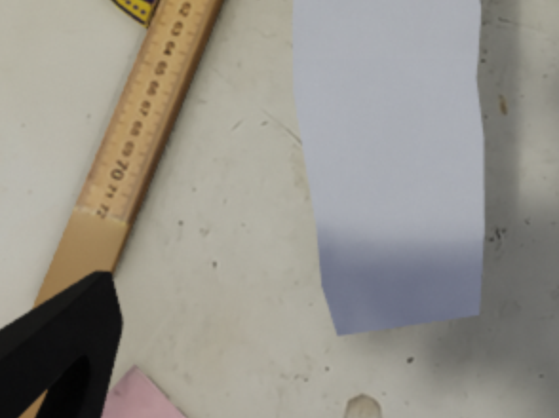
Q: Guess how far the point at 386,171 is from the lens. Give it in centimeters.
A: 17.0
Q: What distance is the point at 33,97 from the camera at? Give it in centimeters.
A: 31.4
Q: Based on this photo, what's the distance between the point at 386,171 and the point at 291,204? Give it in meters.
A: 0.126
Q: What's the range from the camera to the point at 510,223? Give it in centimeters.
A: 27.7
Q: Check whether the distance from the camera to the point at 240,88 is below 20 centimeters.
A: no
